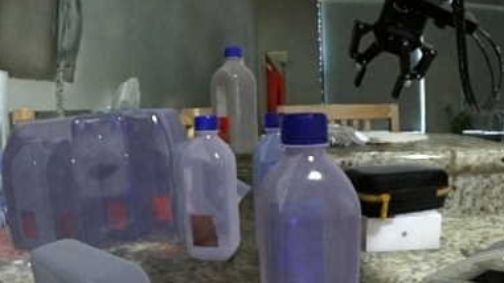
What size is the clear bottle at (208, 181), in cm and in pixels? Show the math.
Physical size ~ 18.0 cm
Endpoints: (205, 115), (213, 260)
Size in the image = sqrt((213 - 205)**2 + (260 - 115)**2) = 145 px
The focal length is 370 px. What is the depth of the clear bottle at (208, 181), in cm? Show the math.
Depth = focal length * physical size / size in the image = 370 * 18.0 / 145 = 45.9 cm
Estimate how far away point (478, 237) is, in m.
0.476
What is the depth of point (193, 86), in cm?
220.6
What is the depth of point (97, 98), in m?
1.188
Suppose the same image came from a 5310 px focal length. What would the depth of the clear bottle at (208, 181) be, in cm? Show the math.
Depth = focal length * physical size / size in the image = 5310 * 18.0 / 145 = 659.2 cm
